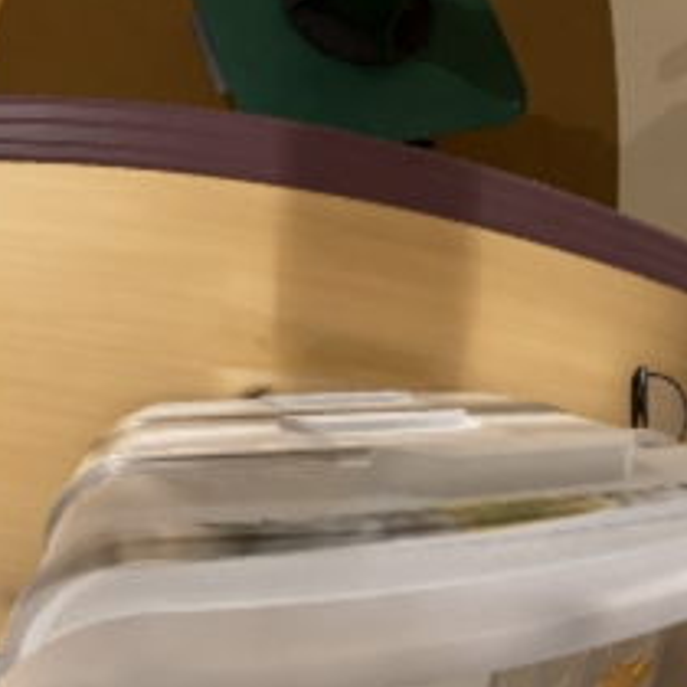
[INFO] camera proximity point (197, 587) vs point (508, 613): Point (508, 613).
[INFO] depth gap point (269, 547) vs point (178, 659): 39 mm.
[INFO] depth reading for point (207, 678): 59 mm.
